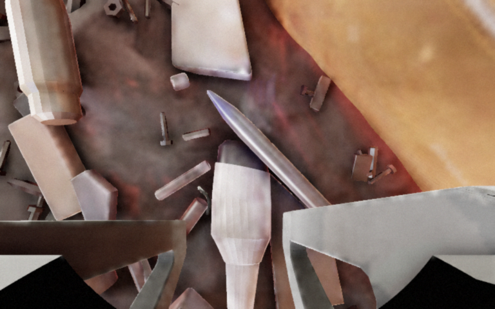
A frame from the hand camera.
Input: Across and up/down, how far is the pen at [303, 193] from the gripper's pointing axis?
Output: 32 millimeters right / 14 millimeters up
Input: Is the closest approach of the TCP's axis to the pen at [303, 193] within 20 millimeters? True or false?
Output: False
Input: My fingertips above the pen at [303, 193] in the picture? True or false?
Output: False
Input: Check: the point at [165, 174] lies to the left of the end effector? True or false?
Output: True
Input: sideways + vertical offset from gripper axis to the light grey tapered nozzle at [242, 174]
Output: 3 millimeters right / 23 millimeters up
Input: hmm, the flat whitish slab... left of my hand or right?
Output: Left
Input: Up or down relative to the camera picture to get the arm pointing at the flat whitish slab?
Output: Up
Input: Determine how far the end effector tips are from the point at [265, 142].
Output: 41 millimeters
